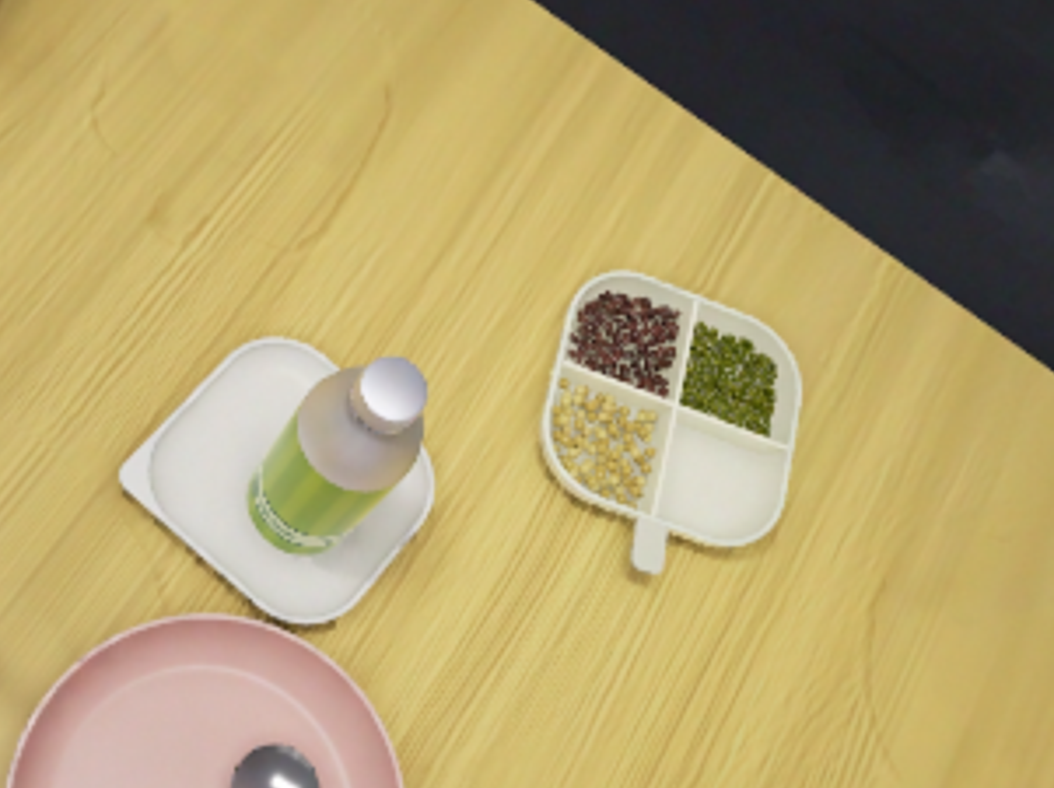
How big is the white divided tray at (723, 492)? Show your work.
Actual size ~ 15.4 cm
Opposite edges: (546, 399), (791, 460)
Apparent size = sqrt((791 - 546)**2 + (460 - 399)**2) = 252 px
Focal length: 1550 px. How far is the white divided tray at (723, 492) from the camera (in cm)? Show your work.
Distance from the camera = focal length * actual size / apparent size = 1550 * 15.4 / 252 = 94.7 cm
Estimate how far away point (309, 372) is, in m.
0.88
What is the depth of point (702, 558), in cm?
91.5
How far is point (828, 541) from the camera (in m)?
0.94
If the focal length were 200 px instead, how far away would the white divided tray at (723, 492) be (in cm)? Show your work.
Distance from the camera = focal length * actual size / apparent size = 200 * 15.4 / 252 = 12.2 cm
